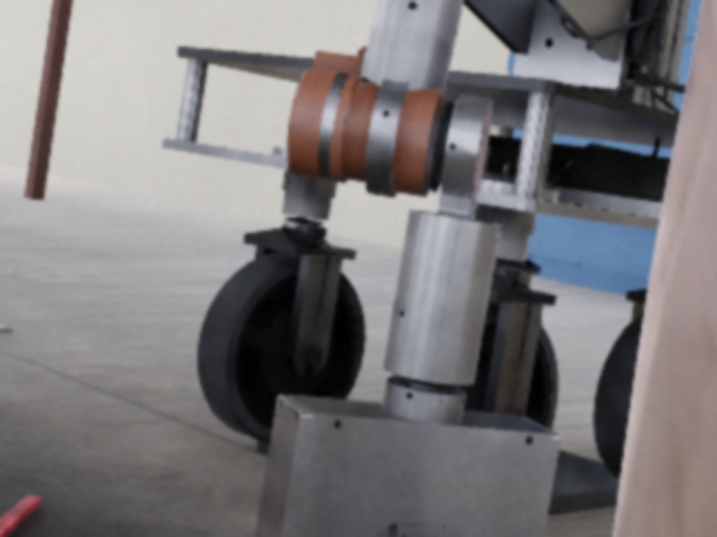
**Question:** farther from camera: the spot at 667,296 or the spot at 564,509?
**Answer:** spot at 564,509

**Question:** Tell me how far into the scene the spot at 553,27 sits, measured from the camera. (in cm) Digits only.
**Answer:** 137.7

**Question:** what is distance of the spot at 342,402 to the camera
(in cm) Digits only.
**Answer:** 68.5

**Question:** Which is more close to camera, the spot at 436,398 or the spot at 251,398?
**Answer:** spot at 436,398

**Question:** Depth to the spot at 496,287, please. (in cm) Digits only.
**Answer:** 110.1

